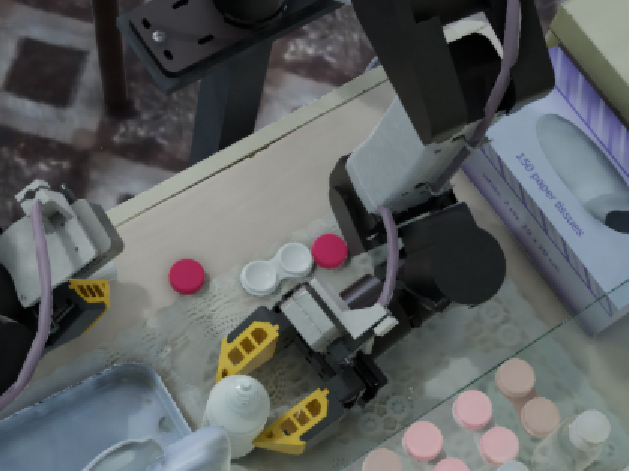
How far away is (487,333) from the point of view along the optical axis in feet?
3.773

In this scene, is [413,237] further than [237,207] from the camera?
No

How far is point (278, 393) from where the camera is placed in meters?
1.106

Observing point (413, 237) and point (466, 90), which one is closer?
point (466, 90)

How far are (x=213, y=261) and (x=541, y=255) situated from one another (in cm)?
26.3

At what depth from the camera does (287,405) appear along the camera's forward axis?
3.619 ft

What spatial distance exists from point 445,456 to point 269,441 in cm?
12.8

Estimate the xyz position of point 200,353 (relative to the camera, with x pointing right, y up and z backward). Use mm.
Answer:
(-87, -90, -1110)

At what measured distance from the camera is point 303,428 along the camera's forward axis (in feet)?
3.397

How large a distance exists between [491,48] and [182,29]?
36.1 centimetres

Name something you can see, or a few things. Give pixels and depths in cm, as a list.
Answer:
- paper tissue box [578,152]: 116.0 cm

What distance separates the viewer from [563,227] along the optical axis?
112.7 cm

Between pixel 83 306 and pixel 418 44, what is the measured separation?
1.036 feet

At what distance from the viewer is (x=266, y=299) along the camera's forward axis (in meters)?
1.135

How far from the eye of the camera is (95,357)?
1.096 meters

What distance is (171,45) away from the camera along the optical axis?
118.8cm

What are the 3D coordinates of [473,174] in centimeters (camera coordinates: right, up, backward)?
(13.2, 5.0, -119.5)

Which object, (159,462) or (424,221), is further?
(424,221)
